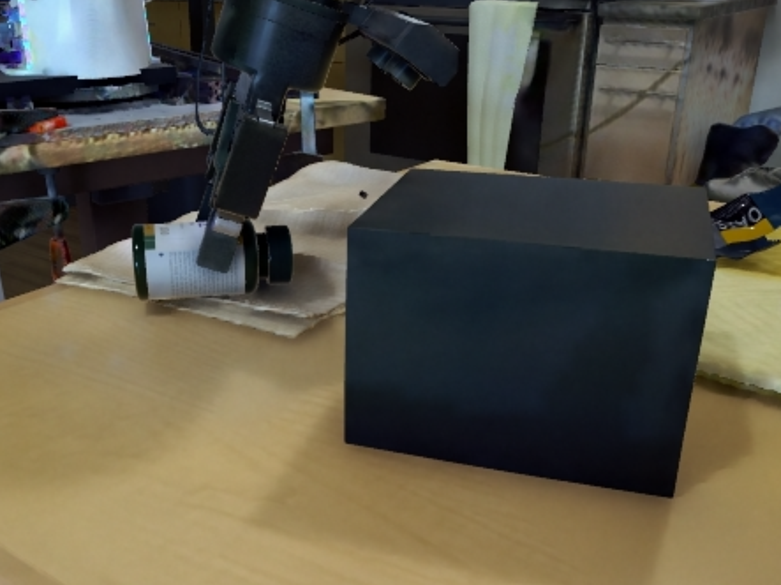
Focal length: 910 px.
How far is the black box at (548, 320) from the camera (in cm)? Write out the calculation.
Physical span ≈ 15.0 cm
Endpoints: (345, 289), (701, 345)
Span in pixels = √((701 − 345)² + (345 − 289)²) = 360 px
Distance from the camera = focal length × physical span / span in pixels = 910 × 15.0 / 360 = 37.9 cm
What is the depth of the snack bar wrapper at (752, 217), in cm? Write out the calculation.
Physical span ≈ 4.2 cm
Endpoints: (744, 194), (764, 250)
Span in pixels = √((764 − 744)² + (250 − 194)²) = 59 px
Distance from the camera = focal length × physical span / span in pixels = 910 × 4.2 / 59 = 64.8 cm
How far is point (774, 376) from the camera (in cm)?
48.0
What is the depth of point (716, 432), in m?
0.451
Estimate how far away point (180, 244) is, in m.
0.583
